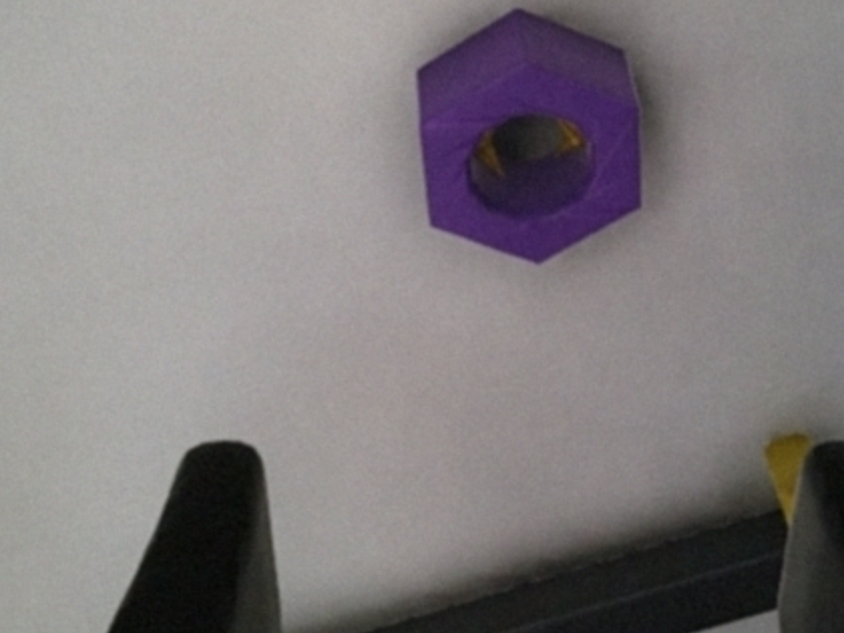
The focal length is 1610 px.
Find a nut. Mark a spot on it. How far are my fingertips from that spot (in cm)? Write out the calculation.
Where the fingertips would meet: pixel (528, 522), depth ~ 13.0 cm
Nut: pixel (517, 73), depth ~ 15.6 cm
Forward = object depth - fingertip depth = 15.6 - 13.0 = 2.6 cm
Right of the fingertips ~ 0.1 cm
Down from the fingertips ~ -3.8 cm
Distance = sqrt(forward**2 + right**2 + down**2) = sqrt(2.6**2 + 0.1**2 + (-3.8)**2) = 4.6 cm
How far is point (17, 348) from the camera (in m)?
0.189
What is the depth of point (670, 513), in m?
0.209
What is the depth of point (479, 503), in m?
0.207
